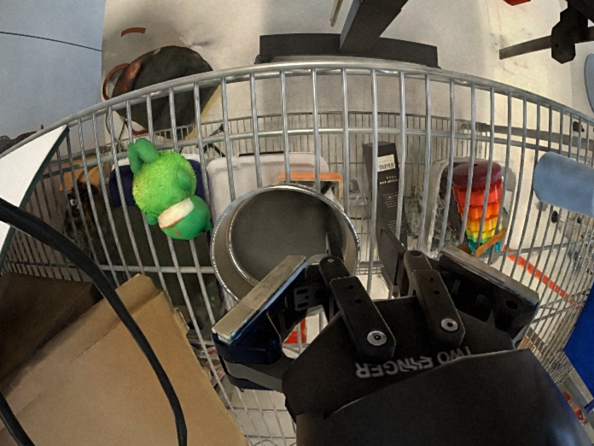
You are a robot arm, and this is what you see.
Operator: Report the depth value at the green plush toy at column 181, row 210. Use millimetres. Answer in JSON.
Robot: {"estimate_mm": 158}
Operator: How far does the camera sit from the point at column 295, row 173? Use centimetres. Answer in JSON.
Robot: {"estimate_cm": 59.0}
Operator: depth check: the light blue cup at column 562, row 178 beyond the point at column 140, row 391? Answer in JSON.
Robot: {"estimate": false}
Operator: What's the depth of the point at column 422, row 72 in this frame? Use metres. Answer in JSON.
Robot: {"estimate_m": 0.142}
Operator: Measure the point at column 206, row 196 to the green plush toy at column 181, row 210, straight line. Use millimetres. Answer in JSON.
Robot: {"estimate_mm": 28}
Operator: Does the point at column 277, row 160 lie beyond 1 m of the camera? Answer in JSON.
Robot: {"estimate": false}
